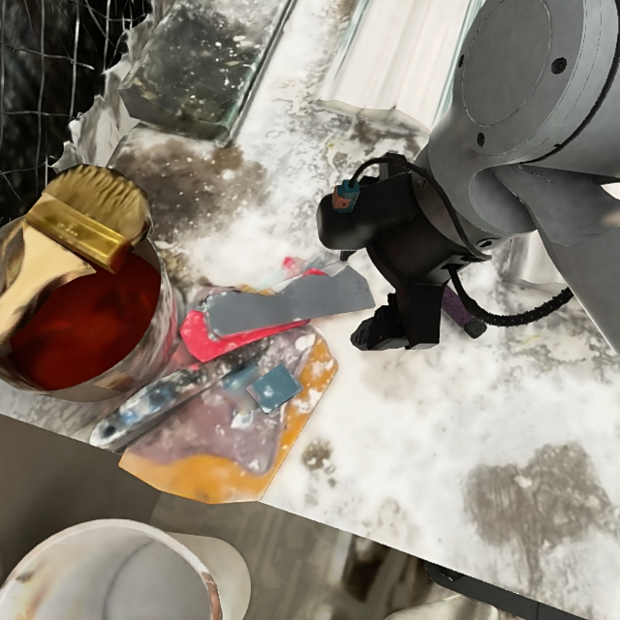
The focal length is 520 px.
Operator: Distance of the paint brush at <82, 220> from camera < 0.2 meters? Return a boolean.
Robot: false
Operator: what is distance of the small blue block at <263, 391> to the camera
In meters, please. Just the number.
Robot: 0.464
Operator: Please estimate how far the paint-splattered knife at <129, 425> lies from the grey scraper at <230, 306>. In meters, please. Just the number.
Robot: 0.136
